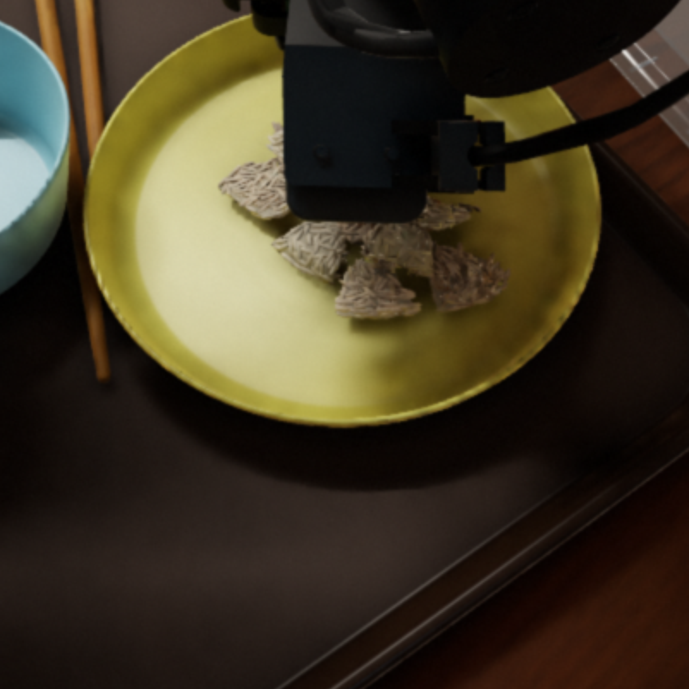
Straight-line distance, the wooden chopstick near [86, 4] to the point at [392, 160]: 8.0 inches.
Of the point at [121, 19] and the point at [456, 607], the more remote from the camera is the point at [121, 19].
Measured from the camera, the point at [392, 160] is 12.0 inches away.
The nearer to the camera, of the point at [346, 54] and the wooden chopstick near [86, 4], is the point at [346, 54].
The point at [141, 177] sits 16.0 inches from the camera.
